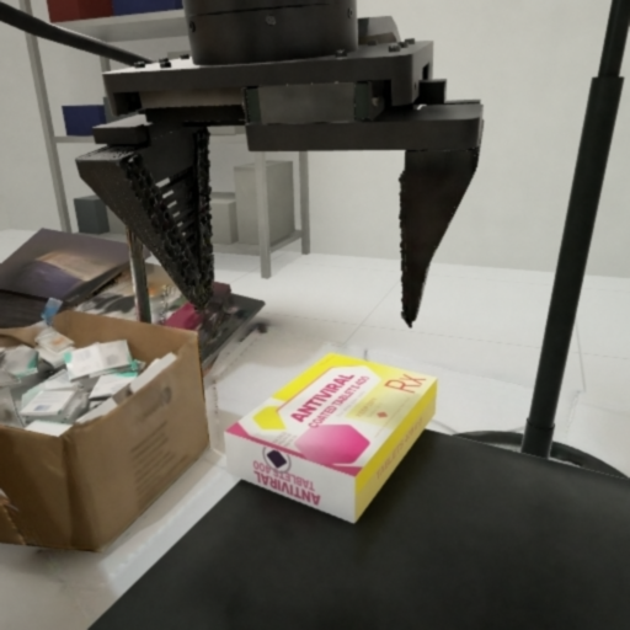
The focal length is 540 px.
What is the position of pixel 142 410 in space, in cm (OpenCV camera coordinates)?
(-26.2, 14.4, 81.3)

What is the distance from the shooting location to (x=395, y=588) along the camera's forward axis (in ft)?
0.667

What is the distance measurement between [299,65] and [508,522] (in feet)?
0.662

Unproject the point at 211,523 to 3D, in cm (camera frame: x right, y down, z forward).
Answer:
(-4.6, 9.2, 23.8)

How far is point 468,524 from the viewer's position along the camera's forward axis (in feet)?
0.767

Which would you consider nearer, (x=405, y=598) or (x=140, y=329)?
(x=405, y=598)

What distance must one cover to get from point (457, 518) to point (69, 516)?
0.683m

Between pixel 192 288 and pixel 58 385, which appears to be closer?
pixel 192 288

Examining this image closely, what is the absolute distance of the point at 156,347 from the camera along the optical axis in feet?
3.155

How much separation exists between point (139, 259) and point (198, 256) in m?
0.873

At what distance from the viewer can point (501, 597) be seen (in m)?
0.199

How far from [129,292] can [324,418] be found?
1.351 metres

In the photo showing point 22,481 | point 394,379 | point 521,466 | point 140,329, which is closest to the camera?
point 521,466

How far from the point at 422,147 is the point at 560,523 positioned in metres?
0.177

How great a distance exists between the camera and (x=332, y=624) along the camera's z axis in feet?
0.622

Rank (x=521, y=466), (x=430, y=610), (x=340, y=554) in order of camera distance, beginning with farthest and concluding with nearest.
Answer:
(x=521, y=466) → (x=340, y=554) → (x=430, y=610)

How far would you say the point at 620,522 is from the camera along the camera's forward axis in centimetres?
23.3

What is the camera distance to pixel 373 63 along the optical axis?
148 millimetres

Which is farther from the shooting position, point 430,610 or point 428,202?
point 430,610

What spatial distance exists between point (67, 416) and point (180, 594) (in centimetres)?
75.0

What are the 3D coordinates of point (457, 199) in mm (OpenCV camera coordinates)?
(43, -35, 162)

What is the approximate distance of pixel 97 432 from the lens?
735 millimetres

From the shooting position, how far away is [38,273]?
59.91 inches
